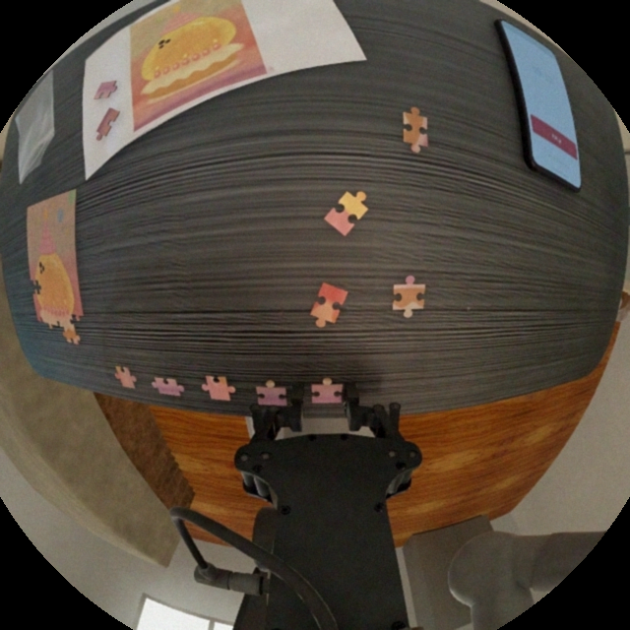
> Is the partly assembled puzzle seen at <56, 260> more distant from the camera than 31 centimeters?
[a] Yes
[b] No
b
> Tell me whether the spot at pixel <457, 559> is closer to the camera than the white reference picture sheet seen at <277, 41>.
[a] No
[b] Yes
a
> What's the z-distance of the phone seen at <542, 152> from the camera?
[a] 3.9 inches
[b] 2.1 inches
a
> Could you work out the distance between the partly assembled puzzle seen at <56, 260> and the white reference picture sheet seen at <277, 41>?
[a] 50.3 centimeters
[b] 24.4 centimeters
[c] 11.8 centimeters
b
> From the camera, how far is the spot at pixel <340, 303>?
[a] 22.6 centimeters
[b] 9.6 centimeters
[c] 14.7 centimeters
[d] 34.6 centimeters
c
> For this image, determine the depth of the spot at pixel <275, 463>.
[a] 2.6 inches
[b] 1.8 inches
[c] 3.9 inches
c
